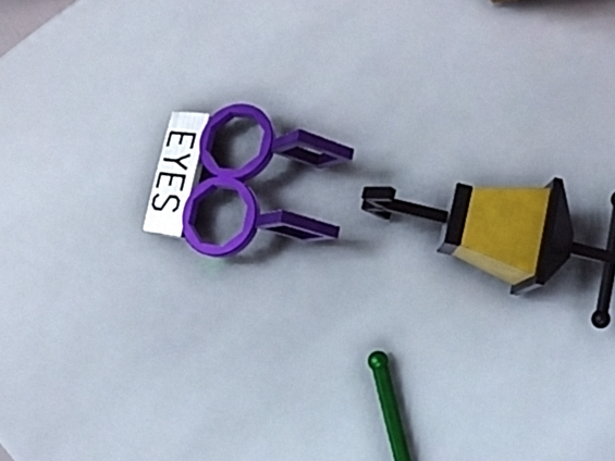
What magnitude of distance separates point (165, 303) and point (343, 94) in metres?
0.075

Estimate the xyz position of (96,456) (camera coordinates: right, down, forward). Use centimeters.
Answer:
(-5.8, 6.0, 16.2)

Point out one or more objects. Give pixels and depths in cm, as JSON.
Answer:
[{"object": "purple toy glasses", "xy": [174, 188], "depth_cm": 16.9}, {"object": "street lamp", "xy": [531, 221], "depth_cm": 14.5}]

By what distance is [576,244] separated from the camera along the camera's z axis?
15.1 cm

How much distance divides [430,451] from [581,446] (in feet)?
0.137

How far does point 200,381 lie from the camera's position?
0.165 m

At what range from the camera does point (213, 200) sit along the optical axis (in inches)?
6.83

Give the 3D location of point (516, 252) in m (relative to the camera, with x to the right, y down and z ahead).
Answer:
(0.048, 0.005, 0.144)

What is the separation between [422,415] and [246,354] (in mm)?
48

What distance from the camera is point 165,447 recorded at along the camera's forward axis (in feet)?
0.532

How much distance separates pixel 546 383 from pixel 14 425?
147mm

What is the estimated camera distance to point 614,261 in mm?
150

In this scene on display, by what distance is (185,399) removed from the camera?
0.164 metres

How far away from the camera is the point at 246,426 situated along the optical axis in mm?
162

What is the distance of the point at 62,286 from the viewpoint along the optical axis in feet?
0.562
